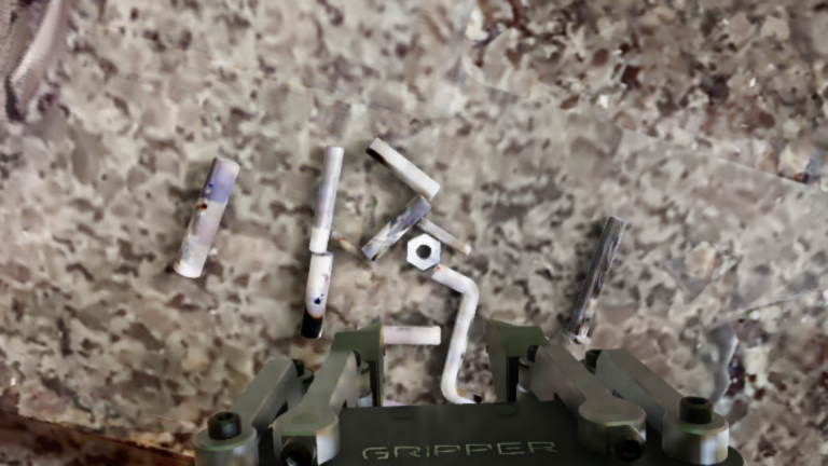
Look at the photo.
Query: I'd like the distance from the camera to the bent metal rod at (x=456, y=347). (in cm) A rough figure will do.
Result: Estimated at 27 cm.
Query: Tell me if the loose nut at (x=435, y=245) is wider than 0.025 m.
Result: No.
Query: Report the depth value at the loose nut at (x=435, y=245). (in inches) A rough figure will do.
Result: Around 11 in.
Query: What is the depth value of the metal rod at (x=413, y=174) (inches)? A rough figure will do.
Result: The metal rod at (x=413, y=174) sits about 10 in away.
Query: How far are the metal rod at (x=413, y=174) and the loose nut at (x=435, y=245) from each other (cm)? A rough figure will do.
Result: That's roughly 3 cm.
